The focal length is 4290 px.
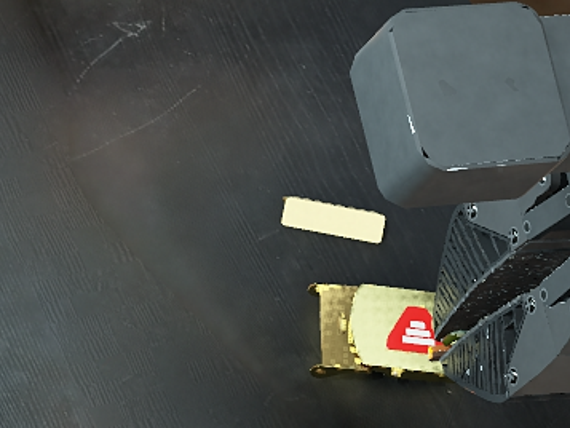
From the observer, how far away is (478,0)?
2573 millimetres

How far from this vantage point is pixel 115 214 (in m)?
1.438

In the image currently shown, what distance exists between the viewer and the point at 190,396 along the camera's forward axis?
139.1 centimetres

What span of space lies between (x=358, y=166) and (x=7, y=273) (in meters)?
0.131

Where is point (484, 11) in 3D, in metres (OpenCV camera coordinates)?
(0.053, -0.054, 1.142)

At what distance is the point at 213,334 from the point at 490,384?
0.423ft

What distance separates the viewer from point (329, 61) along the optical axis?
149.5 centimetres

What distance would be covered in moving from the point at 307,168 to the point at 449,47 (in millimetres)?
331

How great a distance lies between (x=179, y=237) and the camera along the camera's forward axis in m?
1.435

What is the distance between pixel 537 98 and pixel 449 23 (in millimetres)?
31

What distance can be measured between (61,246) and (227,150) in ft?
0.240

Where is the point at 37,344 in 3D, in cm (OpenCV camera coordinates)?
(-8.1, 4.2, 139.8)

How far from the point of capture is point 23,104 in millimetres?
1466

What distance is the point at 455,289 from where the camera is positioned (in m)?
1.332

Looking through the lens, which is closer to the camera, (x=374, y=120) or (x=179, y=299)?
(x=374, y=120)

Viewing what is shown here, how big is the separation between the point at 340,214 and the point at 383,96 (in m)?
0.313

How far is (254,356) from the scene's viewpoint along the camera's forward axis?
1405mm

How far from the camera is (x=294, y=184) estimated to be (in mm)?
1456

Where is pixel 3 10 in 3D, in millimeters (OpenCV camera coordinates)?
(-98, -71, 1494)
